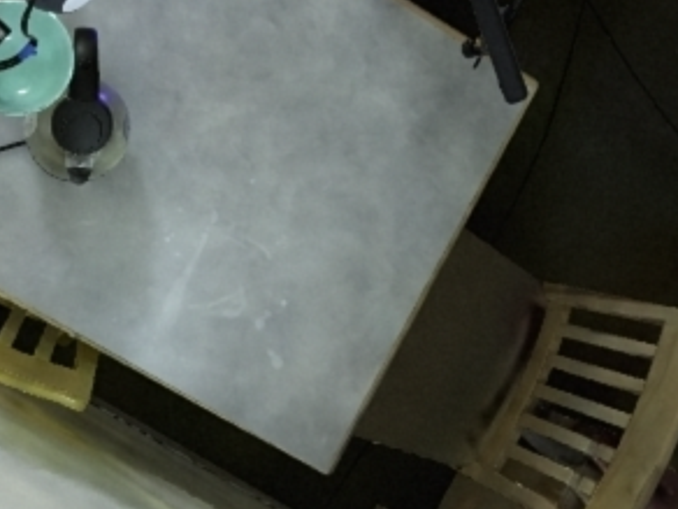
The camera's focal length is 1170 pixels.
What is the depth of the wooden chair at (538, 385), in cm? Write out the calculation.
True size ≈ 41.3 cm
Opposite edges: (492, 490), (583, 288)
Size in the image = √((583 − 492)² + (490 − 288)²) = 222 px
Depth = focal length × true size ÷ size in the image = 1170 × 41.3 ÷ 222 = 217.7 cm
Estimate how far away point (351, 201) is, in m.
1.93
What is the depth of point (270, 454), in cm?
265.7
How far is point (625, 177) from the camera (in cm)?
284.1
